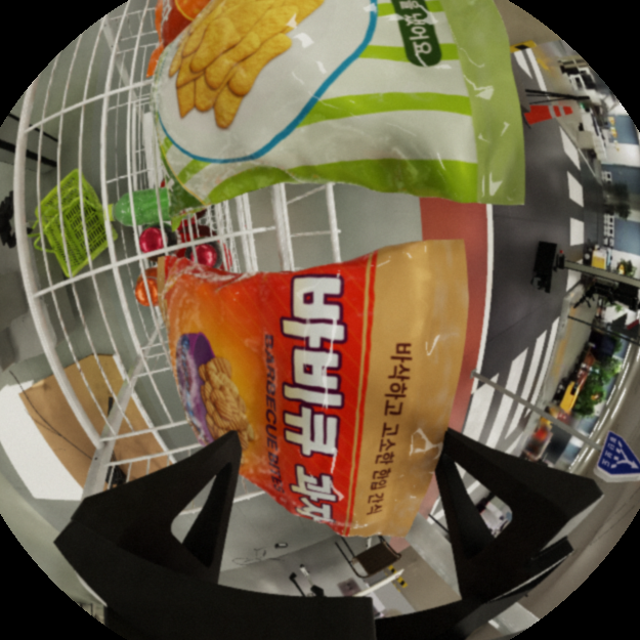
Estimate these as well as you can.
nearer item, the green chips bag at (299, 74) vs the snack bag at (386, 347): The green chips bag.
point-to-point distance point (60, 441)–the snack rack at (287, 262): 1728 mm.
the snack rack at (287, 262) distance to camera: 215 mm.
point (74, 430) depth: 837 mm.
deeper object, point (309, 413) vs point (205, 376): Point (205, 376).
